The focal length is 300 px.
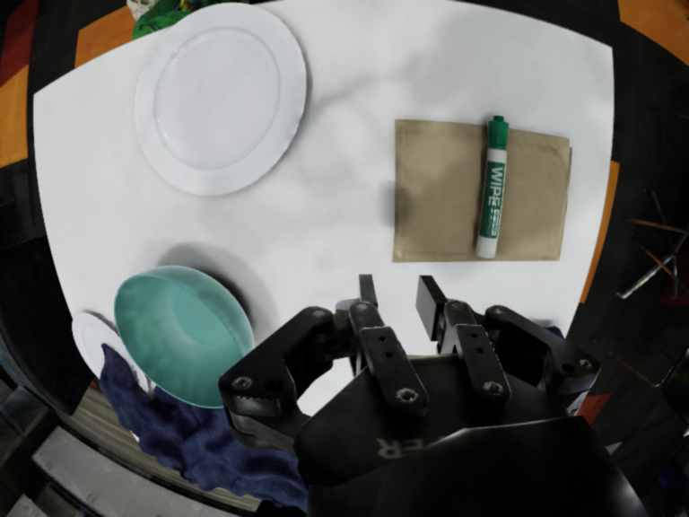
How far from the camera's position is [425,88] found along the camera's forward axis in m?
0.22

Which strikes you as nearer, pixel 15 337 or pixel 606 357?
pixel 15 337

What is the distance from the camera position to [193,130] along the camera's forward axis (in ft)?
0.81

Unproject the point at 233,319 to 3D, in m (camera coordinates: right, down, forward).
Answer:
(-0.099, 0.055, 0.255)

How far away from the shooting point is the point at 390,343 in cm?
9.6

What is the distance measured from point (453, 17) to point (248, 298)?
0.34 meters

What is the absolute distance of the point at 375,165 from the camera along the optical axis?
247mm

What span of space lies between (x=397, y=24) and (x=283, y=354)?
0.26 meters

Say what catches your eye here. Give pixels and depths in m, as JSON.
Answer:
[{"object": "marker", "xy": [489, 210], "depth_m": 0.229}, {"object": "teal bowl", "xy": [153, 313], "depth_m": 0.319}, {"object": "white plate", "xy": [198, 126], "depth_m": 0.246}, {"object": "brown paper", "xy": [415, 258], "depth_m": 0.271}]

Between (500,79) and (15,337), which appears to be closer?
(500,79)

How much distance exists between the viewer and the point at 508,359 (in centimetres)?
12.1

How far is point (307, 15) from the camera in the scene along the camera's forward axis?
202mm

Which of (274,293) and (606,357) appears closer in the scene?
(274,293)

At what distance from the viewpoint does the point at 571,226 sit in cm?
24.1

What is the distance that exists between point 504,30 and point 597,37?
1091mm

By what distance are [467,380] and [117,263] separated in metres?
0.41

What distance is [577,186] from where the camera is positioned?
8.90 inches

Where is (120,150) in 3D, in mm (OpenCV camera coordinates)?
(-253, -122, 264)
